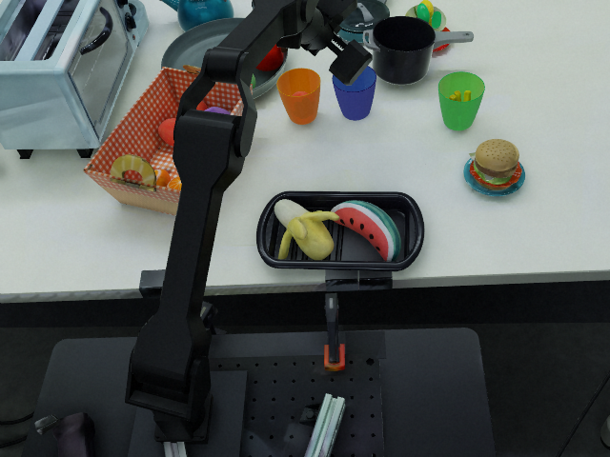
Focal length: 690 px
> How far back from the lens is the banana plushie at x=289, y=211, in inches? Return JSON.
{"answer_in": 41.4}
> Which is the closer of the two, the orange cup at x=298, y=112 or the watermelon plushie at x=381, y=225? Return JSON.
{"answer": "watermelon plushie"}
> Nearer to camera: the black pot at x=405, y=36, or the toy burger at x=491, y=160? Return JSON.
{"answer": "toy burger"}
> Work out how far the surface at x=363, y=208 is from the camera's viewpoint. I need it in inches. Return JSON.
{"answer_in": 41.6}
> The green cup at x=457, y=114 — depth, in inches? Return JSON.
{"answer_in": 45.8}
> how far past the surface at x=50, y=259 is the surface at x=523, y=40, depth-wise
I need it in inches. Return JSON.
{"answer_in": 8.9}
